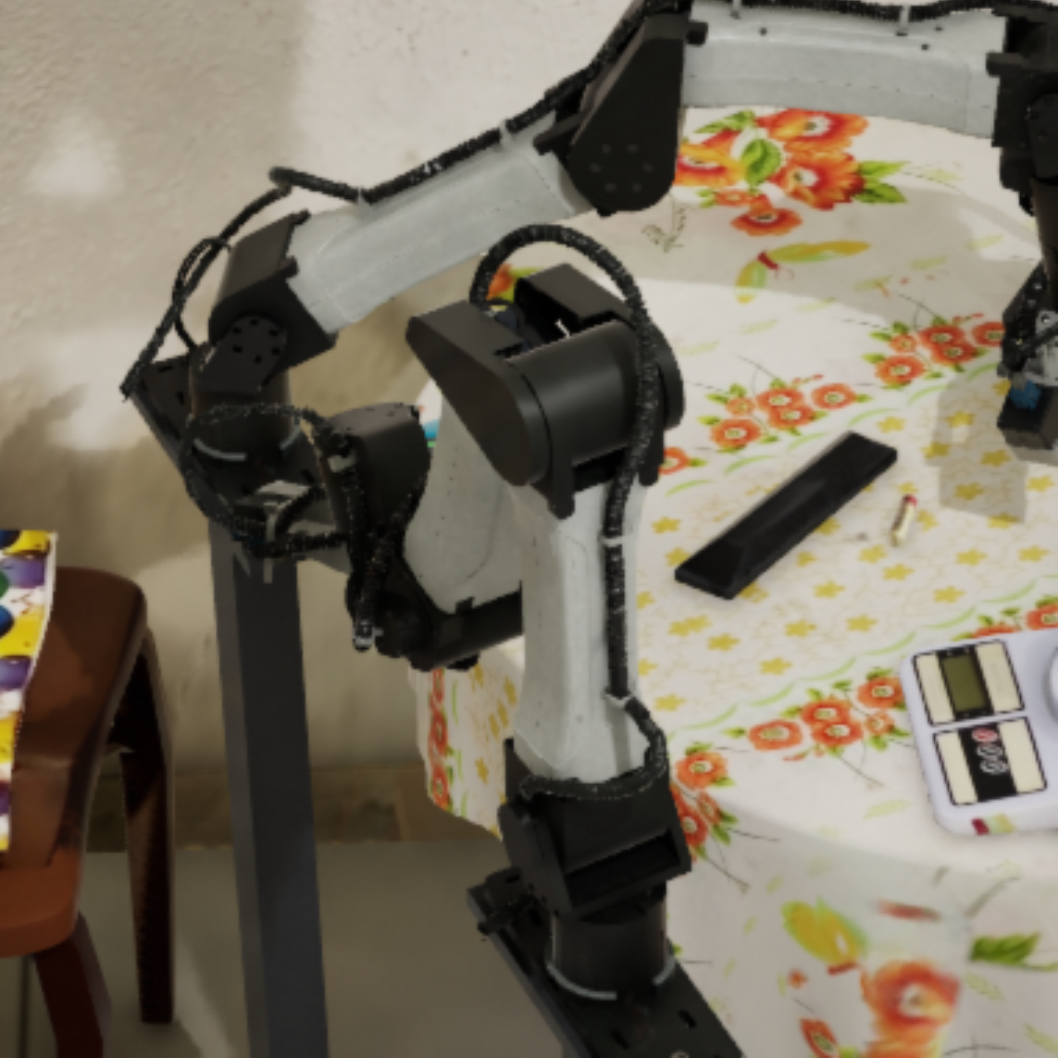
Between the long black bar seen at <851, 467> and the brown wooden chair seen at <56, 762>, the distance is 60 cm.
From where the picture was taken, the brown wooden chair seen at <56, 762> is about 352 cm away.
The breadth of the long black bar seen at <851, 467> is about 4 cm.
